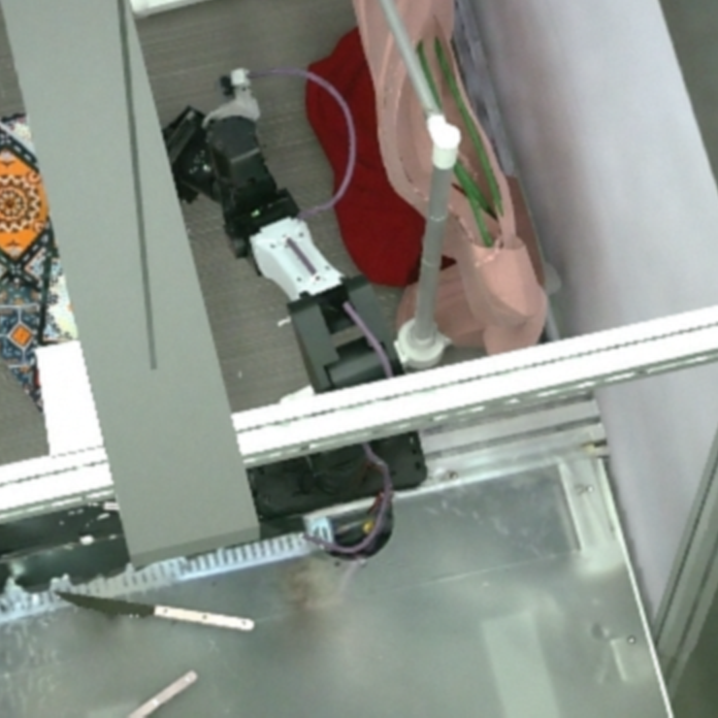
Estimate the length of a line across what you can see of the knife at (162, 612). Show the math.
True size: about 22.3 cm
Edge pixels: (61, 598), (253, 626)
Apparent size = sqrt((253 - 61)^2 + (626 - 598)^2) = 194 px
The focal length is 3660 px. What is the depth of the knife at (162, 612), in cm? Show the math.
Depth = focal length * true size / apparent size = 3660 * 22.3 / 194 = 420.7 cm
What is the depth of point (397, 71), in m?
4.070
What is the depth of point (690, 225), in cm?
357.9
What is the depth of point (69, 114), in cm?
241.4
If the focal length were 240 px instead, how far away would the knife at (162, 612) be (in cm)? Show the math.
Depth = focal length * true size / apparent size = 240 * 22.3 / 194 = 27.6 cm
